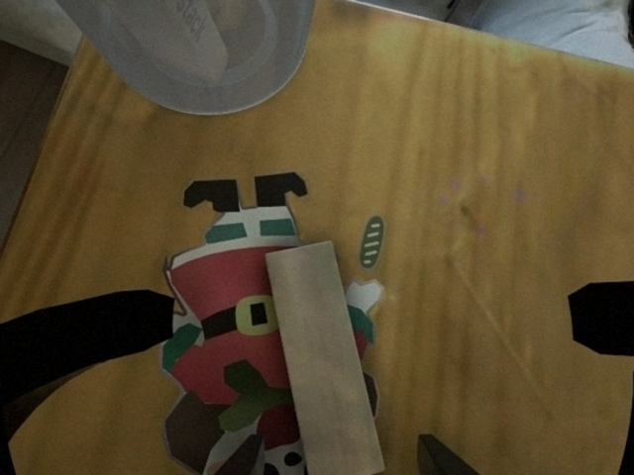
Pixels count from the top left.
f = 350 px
Between point 24,50 and point 232,294, the one that lies farther from the camera is point 24,50.
The depth of point 278,299 is 11.6 centimeters.
The camera sees point 573,460 at a depth of 13.1 centimeters.
The distance between the lens and point 358,336 is 13.1 centimeters.
Seen from the camera, point 494,11 lies at a depth of 85.5 centimeters.
Between point 358,336 and point 232,294, the distance is 4.9 centimeters.
Point 583,457 has a depth from the camera of 13.1 centimeters.
The 3D distance between point 24,50 and point 278,299 comes to 149.6 centimeters.
